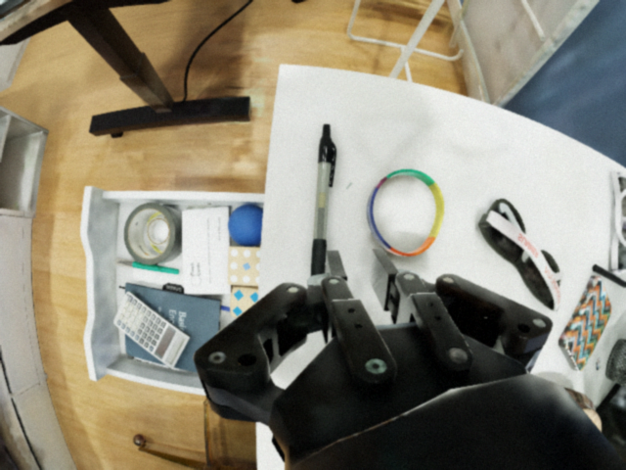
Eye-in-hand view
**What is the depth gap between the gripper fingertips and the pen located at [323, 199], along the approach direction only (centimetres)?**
4.7 centimetres

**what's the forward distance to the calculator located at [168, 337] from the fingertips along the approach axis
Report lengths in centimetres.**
17.9 centimetres

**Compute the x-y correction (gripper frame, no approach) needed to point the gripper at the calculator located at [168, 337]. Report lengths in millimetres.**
Left 249 millimetres, down 216 millimetres

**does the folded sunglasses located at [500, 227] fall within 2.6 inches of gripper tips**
No

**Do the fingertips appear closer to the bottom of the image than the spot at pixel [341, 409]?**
No

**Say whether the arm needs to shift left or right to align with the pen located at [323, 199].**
Left

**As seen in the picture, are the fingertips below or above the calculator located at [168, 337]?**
Above

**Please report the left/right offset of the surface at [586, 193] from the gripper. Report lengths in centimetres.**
Right 32.6 centimetres

